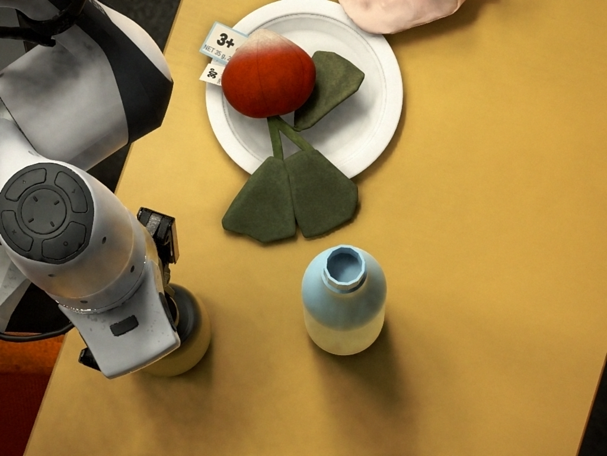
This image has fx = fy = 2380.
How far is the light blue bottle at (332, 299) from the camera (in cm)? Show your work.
Actual size ≈ 6.8 cm
Edge pixels: (302, 299), (385, 299)
Size in pixels = 385 - 302 = 83 px
Depth = focal length × actual size / size in pixels = 2380 × 6.8 / 83 = 195.0 cm
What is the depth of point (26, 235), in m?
1.661
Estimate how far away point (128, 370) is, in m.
1.791
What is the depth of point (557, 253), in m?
2.098
